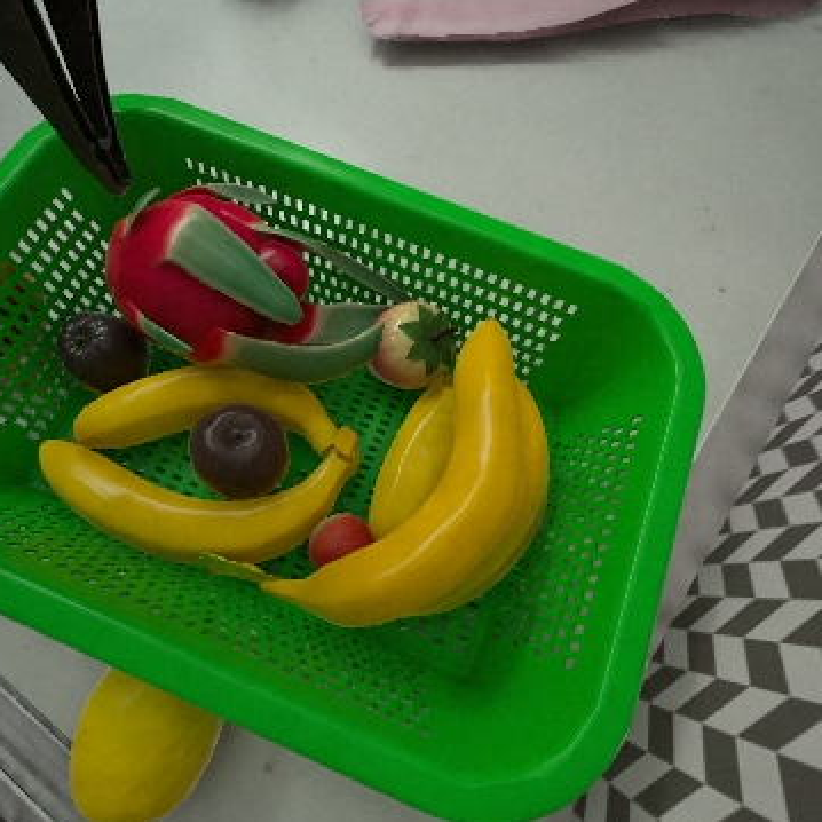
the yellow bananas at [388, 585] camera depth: 182 millimeters.
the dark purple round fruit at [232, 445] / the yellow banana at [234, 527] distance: 44 millimeters.
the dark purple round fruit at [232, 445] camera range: 234 millimeters.
